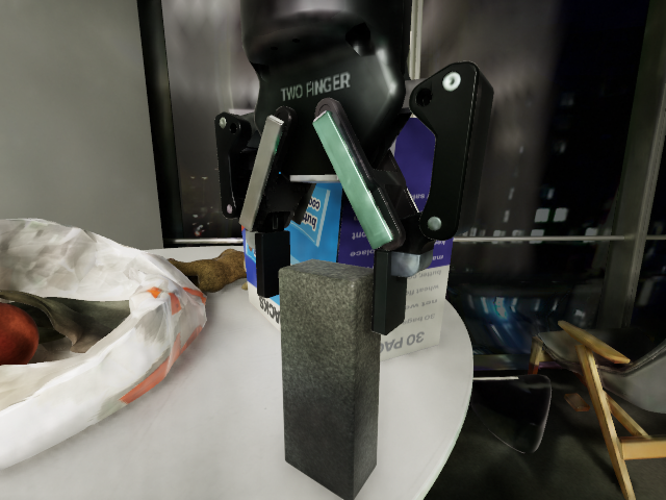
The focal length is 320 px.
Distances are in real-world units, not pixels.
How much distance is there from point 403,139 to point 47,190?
1.32 metres

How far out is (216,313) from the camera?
0.43m

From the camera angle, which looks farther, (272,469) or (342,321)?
(272,469)

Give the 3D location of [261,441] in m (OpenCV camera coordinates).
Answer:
(-0.048, 0.130, 0.215)

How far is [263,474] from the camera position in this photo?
19.0 cm

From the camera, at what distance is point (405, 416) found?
0.24m

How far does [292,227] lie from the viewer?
32.4 cm

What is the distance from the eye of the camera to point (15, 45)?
970mm

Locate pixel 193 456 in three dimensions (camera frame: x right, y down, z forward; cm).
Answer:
(-9.0, 13.2, 20.2)

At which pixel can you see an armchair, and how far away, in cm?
[636, 374], 131.3 cm

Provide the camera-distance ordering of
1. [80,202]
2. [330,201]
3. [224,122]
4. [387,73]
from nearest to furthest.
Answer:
[387,73] < [224,122] < [330,201] < [80,202]

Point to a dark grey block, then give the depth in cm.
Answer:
(321,414), 17.2 cm

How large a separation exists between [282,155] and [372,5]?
0.07 metres

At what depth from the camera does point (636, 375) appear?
1314 mm

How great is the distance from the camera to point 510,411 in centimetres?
150.3

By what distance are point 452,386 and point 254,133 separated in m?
0.25

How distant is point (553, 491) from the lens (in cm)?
131.2

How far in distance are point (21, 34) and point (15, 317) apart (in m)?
1.25

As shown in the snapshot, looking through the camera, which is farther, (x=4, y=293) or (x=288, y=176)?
(x=4, y=293)
